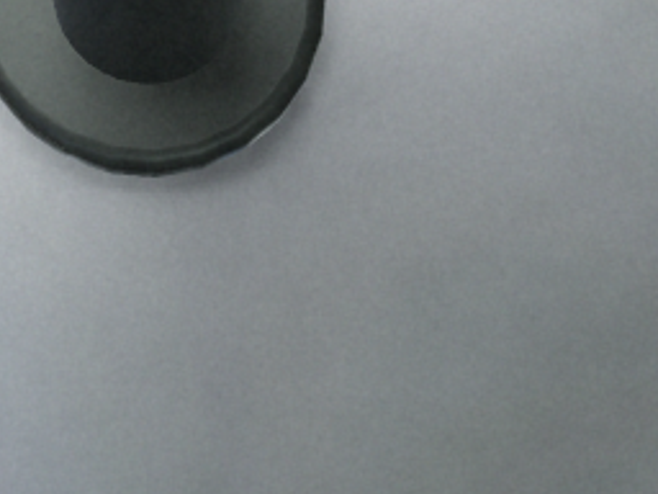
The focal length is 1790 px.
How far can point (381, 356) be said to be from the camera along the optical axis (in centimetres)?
26.3

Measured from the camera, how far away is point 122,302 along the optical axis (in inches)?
10.28

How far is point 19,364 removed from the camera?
0.259m

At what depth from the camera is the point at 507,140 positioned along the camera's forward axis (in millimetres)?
268

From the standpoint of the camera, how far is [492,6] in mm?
270

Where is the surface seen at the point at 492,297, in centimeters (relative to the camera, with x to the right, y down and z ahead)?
(2.4, 0.7, 26.5)

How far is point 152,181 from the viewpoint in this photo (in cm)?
26.3

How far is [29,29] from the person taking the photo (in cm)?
25.3

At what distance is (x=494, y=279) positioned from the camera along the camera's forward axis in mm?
265

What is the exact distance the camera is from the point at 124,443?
10.19 inches
